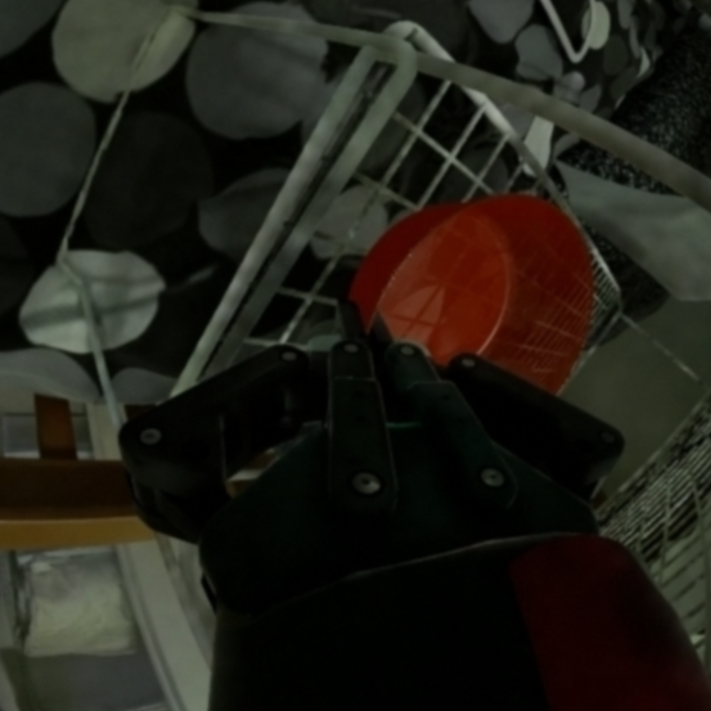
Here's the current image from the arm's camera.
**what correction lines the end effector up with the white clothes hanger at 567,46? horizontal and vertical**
Right by 254 mm / up by 179 mm

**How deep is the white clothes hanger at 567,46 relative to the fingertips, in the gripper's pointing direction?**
~244 mm

